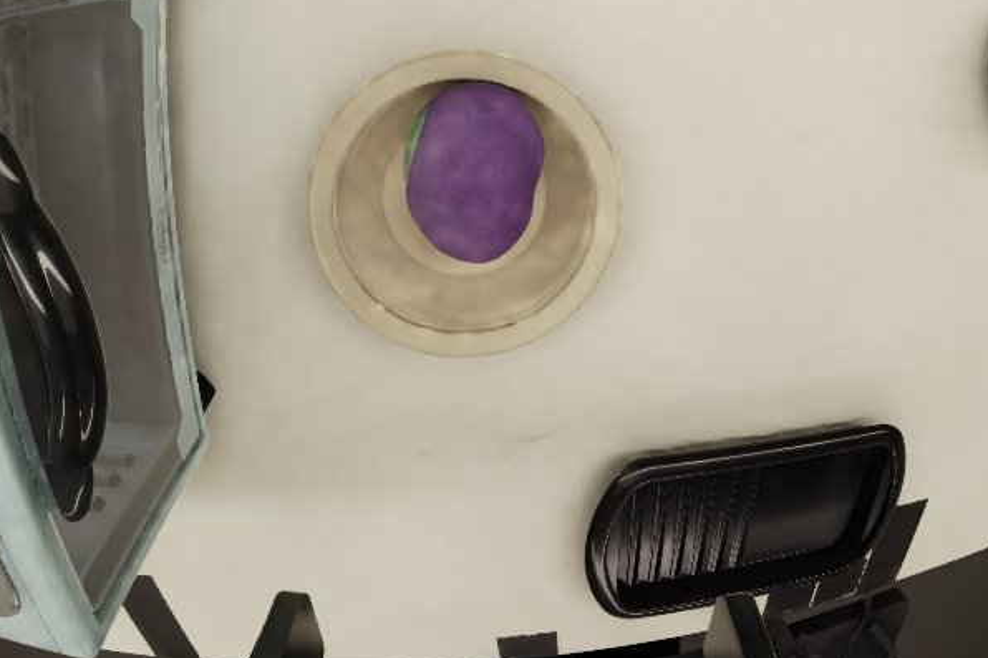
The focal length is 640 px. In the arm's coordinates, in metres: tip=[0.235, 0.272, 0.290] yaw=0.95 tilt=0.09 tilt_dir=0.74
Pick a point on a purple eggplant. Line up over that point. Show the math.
Purple eggplant: pixel (483, 131)
Going straight down, the gripper lands at: (477, 266)
Error right in the picture ≈ 0.002 m
Error up in the picture ≈ 0.081 m
Picture right, in the arm's axes = (cos(yaw), sin(yaw)) = (cos(0.95), sin(0.95)) = (0.582, 0.813)
Picture up, in the arm's axes = (-sin(yaw), cos(yaw)) = (-0.813, 0.582)
Move = error right × picture right + error up × picture up = 0.002 × (0.582, 0.813) + 0.081 × (-0.813, 0.582) = (-0.065, 0.049) m
New position = tip + move = (0.235, 0.272) + (-0.065, 0.049) = (0.170, 0.321) m
Length of the move = √((-0.065)² + 0.049²) = 0.081 m
Lined up before moving (within 0.02 m)? 0.081 ≥ 0.02, so no
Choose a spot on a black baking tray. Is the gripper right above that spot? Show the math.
Black baking tray: pixel (678, 532)
Going straight down, the gripper lands at: (477, 266)
Error right in the picture ≈ 0.144 m
Error up in the picture ≈ -0.210 m
Picture right, in the arm's axes = (cos(yaw), sin(yaw)) = (cos(0.95), sin(0.95)) = (0.582, 0.813)
Picture up, in the arm's axes = (-sin(yaw), cos(yaw)) = (-0.813, 0.582)
Move = error right × picture right + error up × picture up = 0.144 × (0.582, 0.813) + (-0.210) × (-0.813, 0.582) = (0.255, -0.005) m
New position = tip + move = (0.235, 0.272) + (0.255, -0.005) = (0.490, 0.267) m
Length of the move = √(0.255² + (-0.005)²) = 0.255 m
Lined up (within 0.02 m)? 0.255 ≥ 0.02, so no
